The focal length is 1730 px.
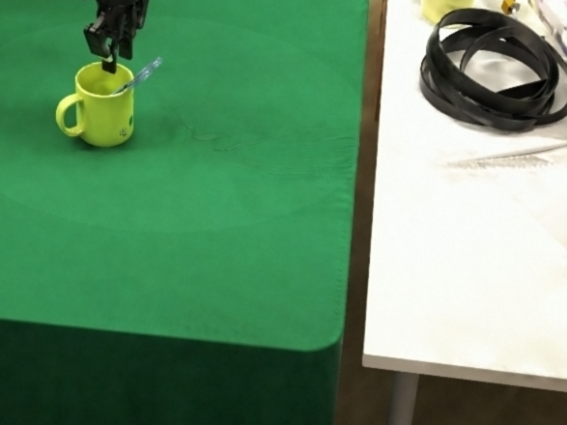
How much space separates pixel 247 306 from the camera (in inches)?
91.57

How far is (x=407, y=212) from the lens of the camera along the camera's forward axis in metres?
2.528

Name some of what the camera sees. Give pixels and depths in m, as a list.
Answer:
- black looped band (473, 88): 2.652 m
- yellow green mug (101, 120): 2.524 m

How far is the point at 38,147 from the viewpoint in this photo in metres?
2.550

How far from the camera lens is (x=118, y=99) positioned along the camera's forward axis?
2.506m

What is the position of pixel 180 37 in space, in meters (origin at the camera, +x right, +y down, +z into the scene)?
(-0.166, -0.281, 2.777)

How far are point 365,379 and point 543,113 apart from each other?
0.753m

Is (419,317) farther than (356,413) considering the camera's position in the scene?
No

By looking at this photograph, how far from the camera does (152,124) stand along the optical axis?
2.607 meters

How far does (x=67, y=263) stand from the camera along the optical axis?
2367 millimetres

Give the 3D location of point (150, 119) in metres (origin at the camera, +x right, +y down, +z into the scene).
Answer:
(-0.201, -0.141, 2.615)

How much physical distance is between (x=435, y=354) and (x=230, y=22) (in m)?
0.759

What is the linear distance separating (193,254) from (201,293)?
76 mm

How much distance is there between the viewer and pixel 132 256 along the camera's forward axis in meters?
2.385

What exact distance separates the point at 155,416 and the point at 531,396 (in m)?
1.073

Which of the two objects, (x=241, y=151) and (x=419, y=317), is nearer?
(x=419, y=317)

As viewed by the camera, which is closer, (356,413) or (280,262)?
(280,262)

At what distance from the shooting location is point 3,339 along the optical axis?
2305 mm
